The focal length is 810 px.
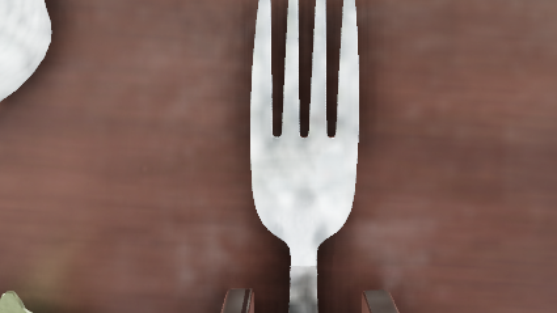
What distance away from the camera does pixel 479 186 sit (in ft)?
0.671

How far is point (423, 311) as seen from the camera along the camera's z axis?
21.1 centimetres

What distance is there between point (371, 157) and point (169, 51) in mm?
57

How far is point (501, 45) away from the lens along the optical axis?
0.198m

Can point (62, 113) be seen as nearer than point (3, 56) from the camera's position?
No

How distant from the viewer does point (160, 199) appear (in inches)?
8.10

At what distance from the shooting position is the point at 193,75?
0.199 meters

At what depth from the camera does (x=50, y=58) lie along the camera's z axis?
0.199 meters

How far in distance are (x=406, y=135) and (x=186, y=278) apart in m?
0.068

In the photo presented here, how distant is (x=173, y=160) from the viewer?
0.668ft

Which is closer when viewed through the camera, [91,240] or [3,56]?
[3,56]

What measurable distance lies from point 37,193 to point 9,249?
0.056ft

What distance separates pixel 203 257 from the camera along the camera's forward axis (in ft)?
0.685

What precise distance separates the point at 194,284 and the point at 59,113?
0.183 feet

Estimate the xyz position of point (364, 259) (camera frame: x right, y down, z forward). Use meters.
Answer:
(0.022, 0.027, 0.209)

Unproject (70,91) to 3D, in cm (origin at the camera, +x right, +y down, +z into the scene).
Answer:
(-5.2, -1.6, 20.0)
